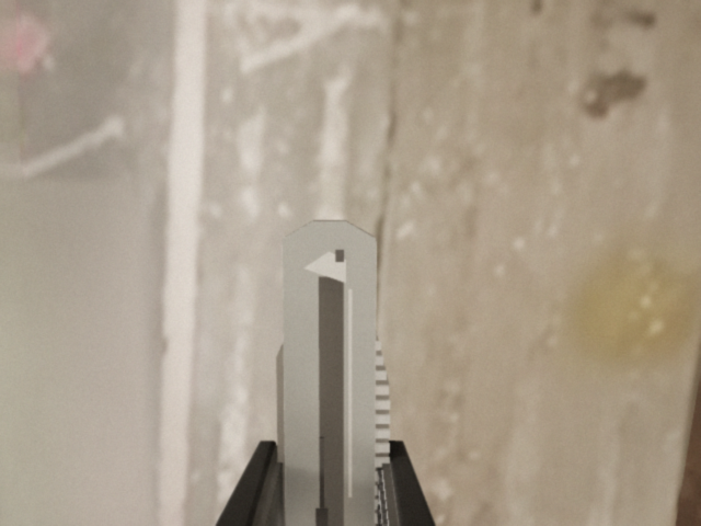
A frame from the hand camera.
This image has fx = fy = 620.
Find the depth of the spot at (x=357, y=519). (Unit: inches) 6.0
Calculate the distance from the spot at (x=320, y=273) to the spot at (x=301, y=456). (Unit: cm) 4.6
